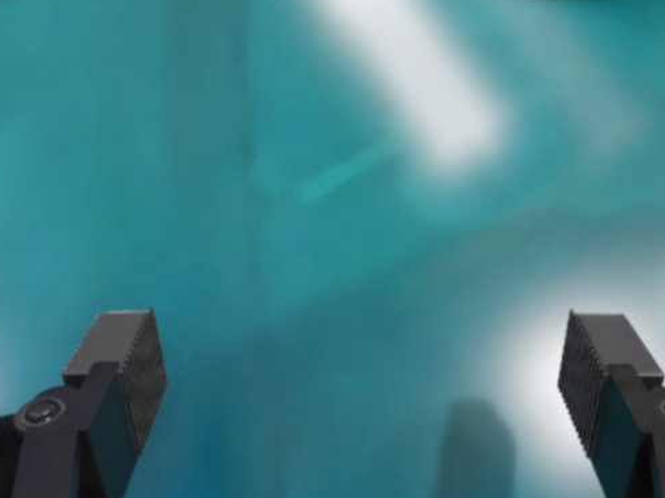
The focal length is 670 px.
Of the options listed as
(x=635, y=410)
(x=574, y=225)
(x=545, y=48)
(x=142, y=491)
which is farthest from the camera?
(x=545, y=48)

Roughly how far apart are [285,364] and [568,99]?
0.10 m

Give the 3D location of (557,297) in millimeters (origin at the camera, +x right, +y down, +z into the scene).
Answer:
(53, 11, 155)

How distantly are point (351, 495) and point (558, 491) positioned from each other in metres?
0.04

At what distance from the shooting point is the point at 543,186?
16.6 centimetres

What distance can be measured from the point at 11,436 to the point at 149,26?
132 millimetres

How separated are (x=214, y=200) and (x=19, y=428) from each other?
87 millimetres

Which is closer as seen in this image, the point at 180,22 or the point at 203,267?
the point at 203,267

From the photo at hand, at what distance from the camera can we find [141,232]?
16.4cm

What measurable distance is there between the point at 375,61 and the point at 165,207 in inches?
2.72

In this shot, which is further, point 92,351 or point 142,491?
point 142,491

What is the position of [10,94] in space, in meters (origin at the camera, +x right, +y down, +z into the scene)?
(-0.086, -0.042, 0.182)

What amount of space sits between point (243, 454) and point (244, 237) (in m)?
0.05

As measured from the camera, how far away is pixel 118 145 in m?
0.17

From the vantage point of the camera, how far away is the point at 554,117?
0.571ft

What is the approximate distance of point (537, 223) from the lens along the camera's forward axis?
162 millimetres

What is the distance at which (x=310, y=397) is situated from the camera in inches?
5.80

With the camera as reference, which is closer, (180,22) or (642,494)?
(642,494)

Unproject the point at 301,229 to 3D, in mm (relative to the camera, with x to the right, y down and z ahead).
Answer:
(-8, -5, 163)

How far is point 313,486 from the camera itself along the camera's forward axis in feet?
0.46

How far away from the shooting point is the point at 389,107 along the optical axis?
0.18 meters

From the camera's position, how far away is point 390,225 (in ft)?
0.54

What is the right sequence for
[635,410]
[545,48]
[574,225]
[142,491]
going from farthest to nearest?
[545,48], [574,225], [142,491], [635,410]
